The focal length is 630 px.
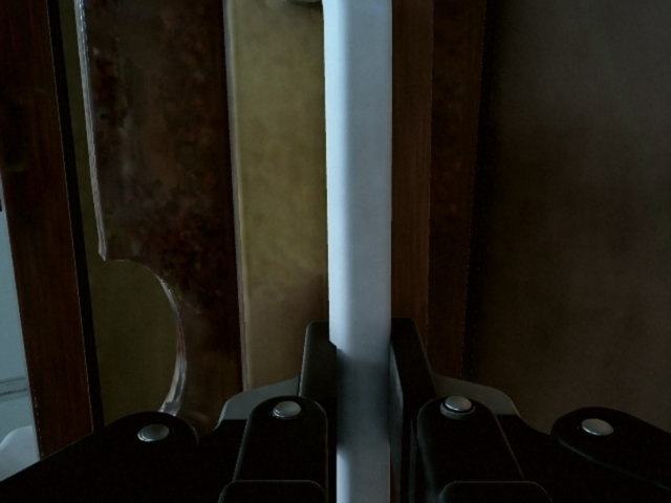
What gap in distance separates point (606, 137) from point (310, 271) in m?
0.158

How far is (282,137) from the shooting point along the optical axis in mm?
136

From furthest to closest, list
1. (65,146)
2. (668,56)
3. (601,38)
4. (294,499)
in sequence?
(65,146) > (601,38) > (668,56) > (294,499)

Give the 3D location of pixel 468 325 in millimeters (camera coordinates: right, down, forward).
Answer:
(69, 38, 328)

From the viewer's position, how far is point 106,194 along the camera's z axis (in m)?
0.127

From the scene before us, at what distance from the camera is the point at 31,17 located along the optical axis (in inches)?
7.98

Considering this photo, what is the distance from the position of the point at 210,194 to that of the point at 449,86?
6.74 inches

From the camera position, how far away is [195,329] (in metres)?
0.141

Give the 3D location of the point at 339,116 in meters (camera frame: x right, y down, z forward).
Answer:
(0.001, -0.024, 0.111)

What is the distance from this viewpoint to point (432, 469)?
0.082 metres

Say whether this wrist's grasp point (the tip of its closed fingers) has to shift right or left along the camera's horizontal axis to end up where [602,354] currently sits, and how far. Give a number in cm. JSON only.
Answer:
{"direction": "right", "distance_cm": 10.4}

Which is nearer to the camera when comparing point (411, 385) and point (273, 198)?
point (411, 385)

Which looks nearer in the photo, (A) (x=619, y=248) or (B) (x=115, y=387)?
(A) (x=619, y=248)

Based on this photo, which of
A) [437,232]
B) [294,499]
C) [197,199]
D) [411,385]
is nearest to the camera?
[294,499]

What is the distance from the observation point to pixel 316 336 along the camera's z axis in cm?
12.6

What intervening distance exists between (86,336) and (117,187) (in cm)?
39.7

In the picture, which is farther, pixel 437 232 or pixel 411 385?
pixel 437 232

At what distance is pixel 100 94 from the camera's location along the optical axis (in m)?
0.122

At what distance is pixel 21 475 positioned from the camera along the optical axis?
7.9 centimetres

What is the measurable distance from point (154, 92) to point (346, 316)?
5.9 centimetres

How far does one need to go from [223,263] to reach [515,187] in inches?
7.46

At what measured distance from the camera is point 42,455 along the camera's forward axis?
23.9 cm

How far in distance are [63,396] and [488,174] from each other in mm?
211

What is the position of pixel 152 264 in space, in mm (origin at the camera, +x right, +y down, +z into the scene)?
(-39, 3, 134)

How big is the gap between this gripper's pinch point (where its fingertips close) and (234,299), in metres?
0.032

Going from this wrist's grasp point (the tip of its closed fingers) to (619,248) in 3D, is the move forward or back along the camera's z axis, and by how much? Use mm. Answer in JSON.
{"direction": "forward", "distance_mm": 108}

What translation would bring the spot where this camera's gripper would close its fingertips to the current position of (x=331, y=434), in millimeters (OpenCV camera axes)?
(-6, 5, -37)
